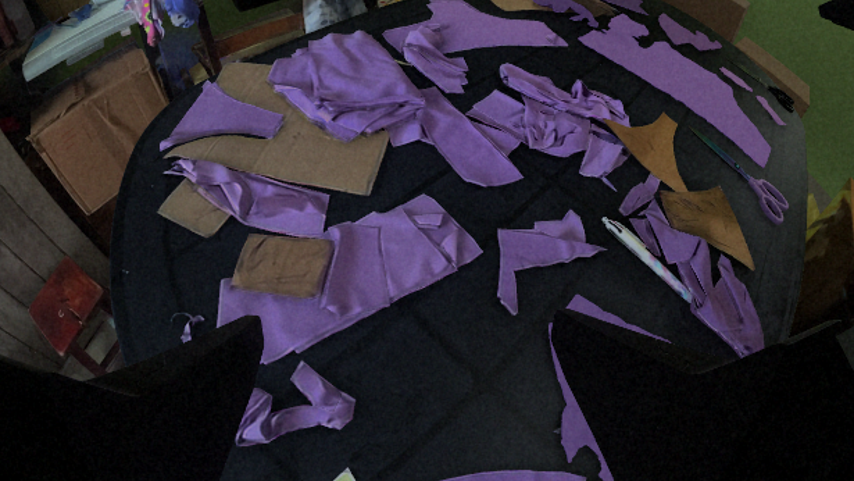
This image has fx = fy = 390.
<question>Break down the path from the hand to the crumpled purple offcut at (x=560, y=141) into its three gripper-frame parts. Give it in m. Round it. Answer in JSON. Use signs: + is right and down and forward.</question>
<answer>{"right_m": 0.20, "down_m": -0.05, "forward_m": 0.33}</answer>
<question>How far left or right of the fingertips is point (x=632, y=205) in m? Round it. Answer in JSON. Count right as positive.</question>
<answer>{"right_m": 0.27}</answer>
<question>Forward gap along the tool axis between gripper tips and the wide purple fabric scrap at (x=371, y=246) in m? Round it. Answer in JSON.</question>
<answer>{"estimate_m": 0.22}</answer>
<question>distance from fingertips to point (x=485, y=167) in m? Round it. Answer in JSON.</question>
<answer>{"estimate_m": 0.32}</answer>
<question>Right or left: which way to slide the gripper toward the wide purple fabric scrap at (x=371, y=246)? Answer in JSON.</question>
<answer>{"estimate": "left"}</answer>
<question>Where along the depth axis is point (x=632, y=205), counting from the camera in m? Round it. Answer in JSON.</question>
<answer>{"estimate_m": 0.37}</answer>
